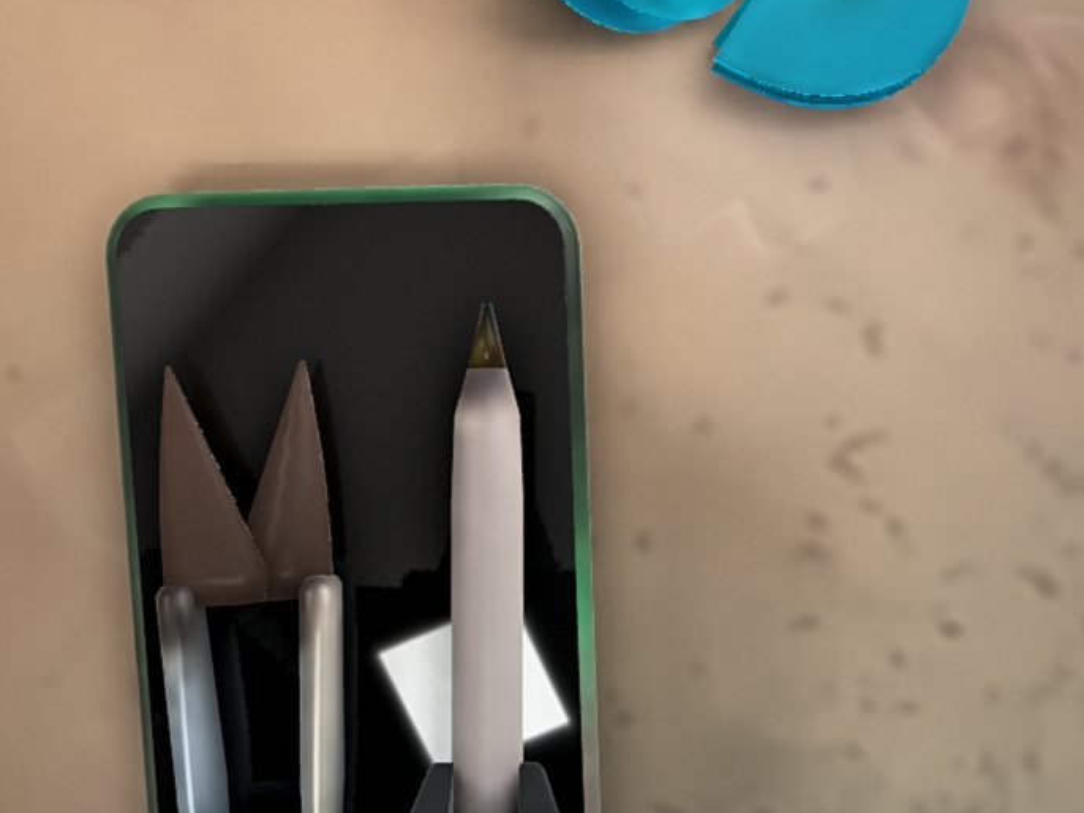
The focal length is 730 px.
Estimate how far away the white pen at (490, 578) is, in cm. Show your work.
Real span: about 1.0 cm
Edge pixels: (452, 578), (523, 578)
Span in the image = 523 - 452 = 71 px
Depth = focal length * real span / span in the image = 730 * 1.0 / 71 = 10.3 cm
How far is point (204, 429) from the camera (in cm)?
12.2
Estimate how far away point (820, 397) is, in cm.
13.9
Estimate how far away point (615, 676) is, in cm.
13.9
